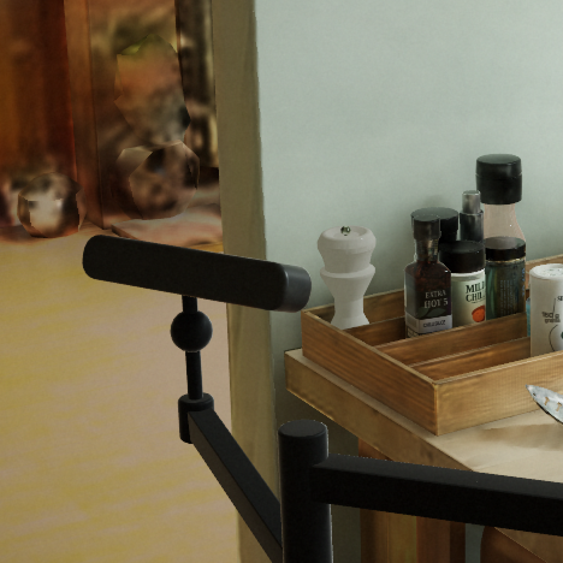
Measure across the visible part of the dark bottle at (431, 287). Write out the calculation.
True span ≈ 4.8 cm
Edges: (404, 289), (450, 287)
Span in pixels = √((450 - 404)² + (289 - 287)²) = 46 px
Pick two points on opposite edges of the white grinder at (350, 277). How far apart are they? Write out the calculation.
True span ≈ 5.3 cm
Edges: (321, 277), (372, 277)
Span in pixels = 372 - 321 = 51 px
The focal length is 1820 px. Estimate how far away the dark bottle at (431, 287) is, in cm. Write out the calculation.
Depth = focal length × true span / span in pixels = 1820 × 4.8 / 46 = 189.9 cm
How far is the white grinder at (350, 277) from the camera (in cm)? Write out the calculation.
Depth = focal length × true span / span in pixels = 1820 × 5.3 / 51 = 189.1 cm
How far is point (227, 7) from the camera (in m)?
1.887
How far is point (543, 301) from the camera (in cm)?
175.9
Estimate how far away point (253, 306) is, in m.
1.127
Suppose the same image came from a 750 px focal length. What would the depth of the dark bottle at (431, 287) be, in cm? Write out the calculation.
Depth = focal length × true span / span in pixels = 750 × 4.8 / 46 = 78.3 cm
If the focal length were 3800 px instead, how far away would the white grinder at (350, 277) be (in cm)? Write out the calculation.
Depth = focal length × true span / span in pixels = 3800 × 5.3 / 51 = 394.9 cm
